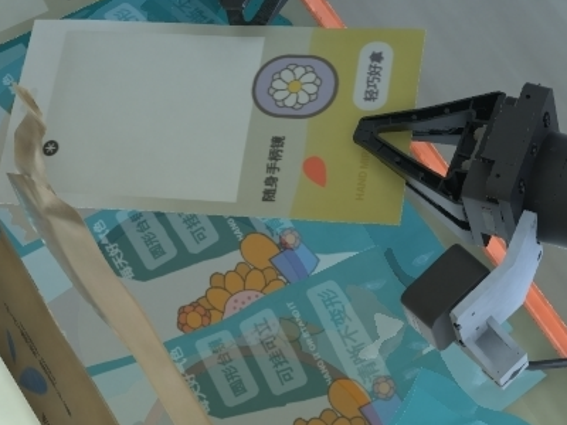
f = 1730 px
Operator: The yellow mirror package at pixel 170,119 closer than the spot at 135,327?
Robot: no
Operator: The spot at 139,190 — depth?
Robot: I'd say 93.3 centimeters.
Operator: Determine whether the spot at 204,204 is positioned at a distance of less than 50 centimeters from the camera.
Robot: no
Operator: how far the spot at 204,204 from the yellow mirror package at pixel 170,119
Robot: That's roughly 5.6 centimeters.
